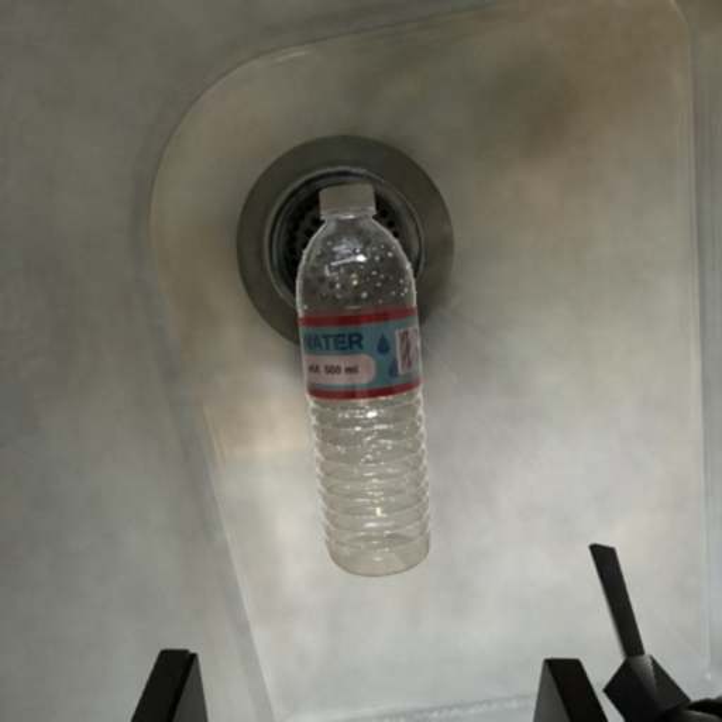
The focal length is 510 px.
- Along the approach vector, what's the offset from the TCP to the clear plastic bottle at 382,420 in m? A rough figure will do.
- 0.14 m
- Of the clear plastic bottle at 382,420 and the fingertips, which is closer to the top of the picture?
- the clear plastic bottle at 382,420
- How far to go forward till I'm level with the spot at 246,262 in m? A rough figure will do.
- 0.21 m
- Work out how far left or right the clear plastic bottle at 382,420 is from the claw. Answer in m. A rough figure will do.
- 0.01 m right
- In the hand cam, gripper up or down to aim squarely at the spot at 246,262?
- up
